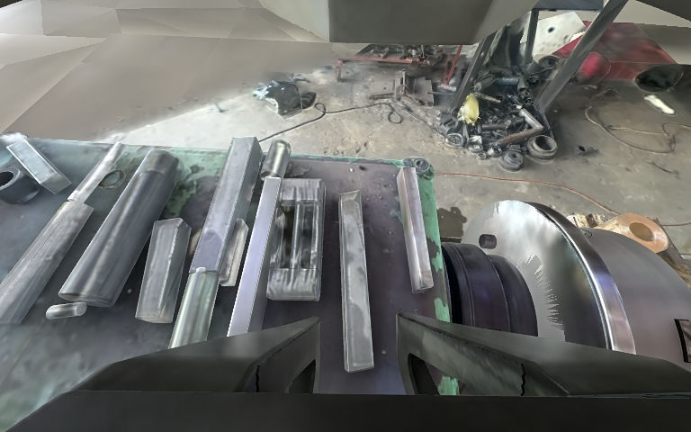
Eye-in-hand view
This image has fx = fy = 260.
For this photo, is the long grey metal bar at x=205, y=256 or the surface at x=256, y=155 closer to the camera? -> long grey metal bar at x=205, y=256
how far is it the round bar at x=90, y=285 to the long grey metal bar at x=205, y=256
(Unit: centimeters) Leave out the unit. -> 4.9
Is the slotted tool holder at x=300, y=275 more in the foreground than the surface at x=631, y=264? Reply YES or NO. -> YES
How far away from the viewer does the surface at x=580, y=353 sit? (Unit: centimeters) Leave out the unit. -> 3.6
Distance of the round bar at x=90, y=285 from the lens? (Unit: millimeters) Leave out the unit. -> 115
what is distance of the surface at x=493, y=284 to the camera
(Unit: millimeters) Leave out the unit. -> 184
